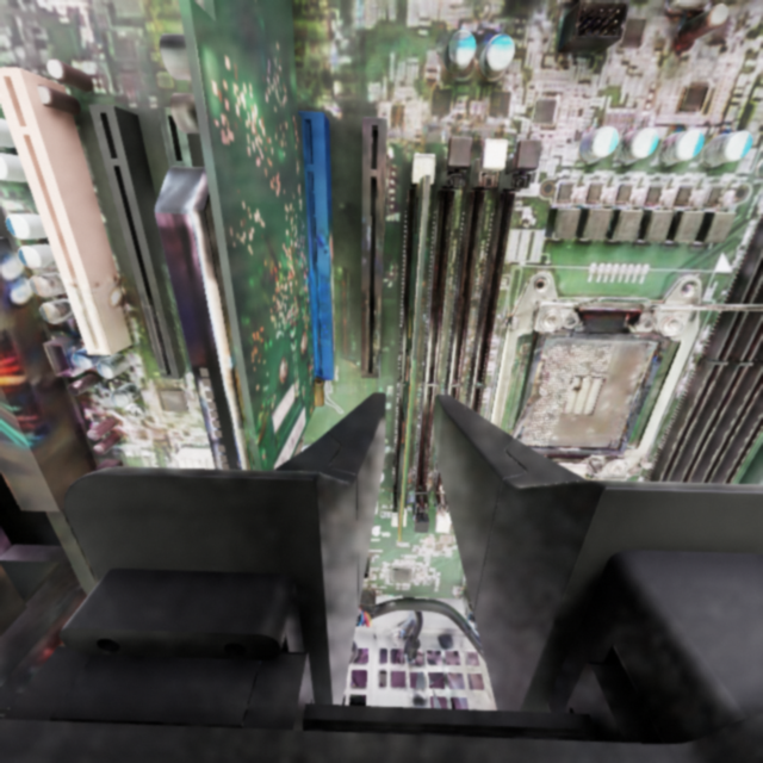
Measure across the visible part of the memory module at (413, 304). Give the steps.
Actual size ≈ 13.1 cm
Edge pixels: (398, 525), (423, 175)
Apparent size = sqrt((423 - 398)^2 + (525 - 175)^2) = 351 px
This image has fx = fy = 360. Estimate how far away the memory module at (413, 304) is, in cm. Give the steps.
Distance = focal length * actual size / apparent size = 360 * 13.1 / 351 = 13.4 cm
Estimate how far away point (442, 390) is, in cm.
15.8
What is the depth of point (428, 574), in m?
0.209
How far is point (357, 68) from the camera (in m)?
0.109
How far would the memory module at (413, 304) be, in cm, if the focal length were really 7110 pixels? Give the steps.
Distance = focal length * actual size / apparent size = 7110 * 13.1 / 351 = 265.4 cm
